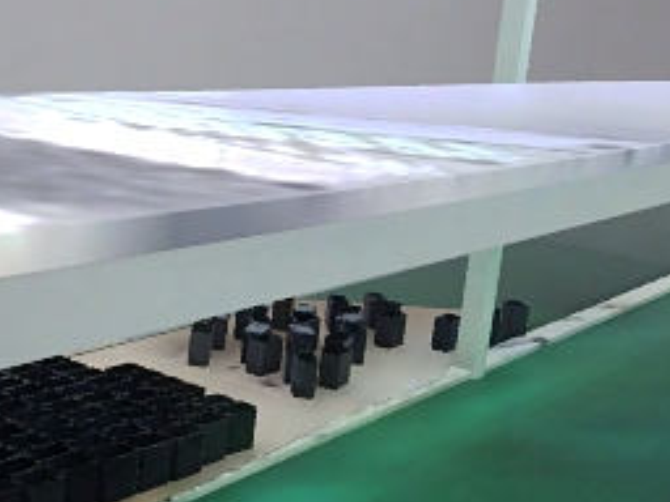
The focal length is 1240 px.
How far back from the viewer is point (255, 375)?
1.805m

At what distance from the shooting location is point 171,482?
4.529 feet

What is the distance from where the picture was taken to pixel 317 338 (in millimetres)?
1974

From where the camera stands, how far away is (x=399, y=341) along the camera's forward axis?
6.777ft

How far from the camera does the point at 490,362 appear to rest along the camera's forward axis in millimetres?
2063

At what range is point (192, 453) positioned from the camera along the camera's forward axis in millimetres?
1397
